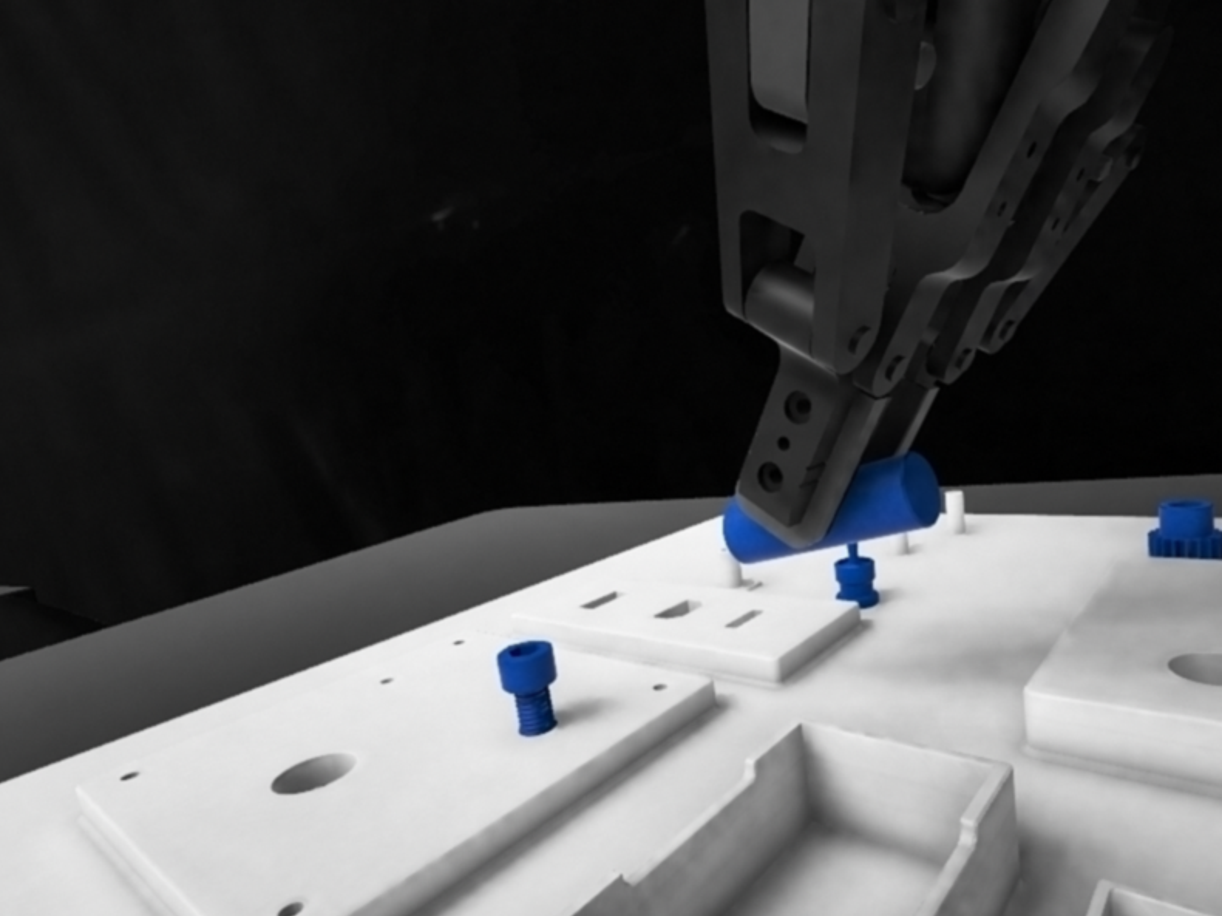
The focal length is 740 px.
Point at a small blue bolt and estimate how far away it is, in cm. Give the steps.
Position in the image: (532, 689)
Edge pixels: (522, 642), (539, 735)
Apparent size = √((539 − 522)² + (735 − 642)²) = 95 px
Physical size ≈ 2.2 cm
Depth = focal length × physical size ÷ apparent size = 740 × 2.2 ÷ 95 = 17.1 cm
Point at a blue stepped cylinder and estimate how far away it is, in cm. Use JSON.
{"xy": [861, 580], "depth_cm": 24.9}
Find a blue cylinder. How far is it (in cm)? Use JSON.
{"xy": [876, 513], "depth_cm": 15.0}
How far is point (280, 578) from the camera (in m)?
0.471
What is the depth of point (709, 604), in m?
0.250
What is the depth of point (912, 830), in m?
0.124
